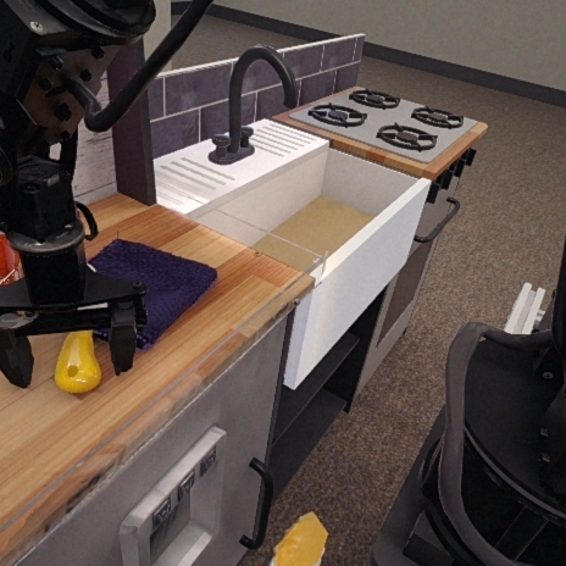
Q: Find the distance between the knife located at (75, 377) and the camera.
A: In camera coordinates, the knife located at (75, 377) has a depth of 31.1 cm.
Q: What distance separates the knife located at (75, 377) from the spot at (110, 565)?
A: A straight line from the knife located at (75, 377) to the spot at (110, 565) would be 16.8 cm long.
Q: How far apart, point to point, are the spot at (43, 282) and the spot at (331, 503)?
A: A straight line from the spot at (43, 282) to the spot at (331, 503) would be 71.3 cm long.
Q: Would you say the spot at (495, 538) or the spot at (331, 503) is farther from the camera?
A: Between the spot at (331, 503) and the spot at (495, 538), the one that lies farther from the camera is the spot at (331, 503).
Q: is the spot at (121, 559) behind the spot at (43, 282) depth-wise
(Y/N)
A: Y.
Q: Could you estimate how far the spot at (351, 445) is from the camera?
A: Measured from the camera, the spot at (351, 445) is 94.0 cm away.
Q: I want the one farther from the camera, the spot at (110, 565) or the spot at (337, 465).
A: Comparing the spot at (110, 565) with the spot at (337, 465), the object at greater depth is the spot at (337, 465).
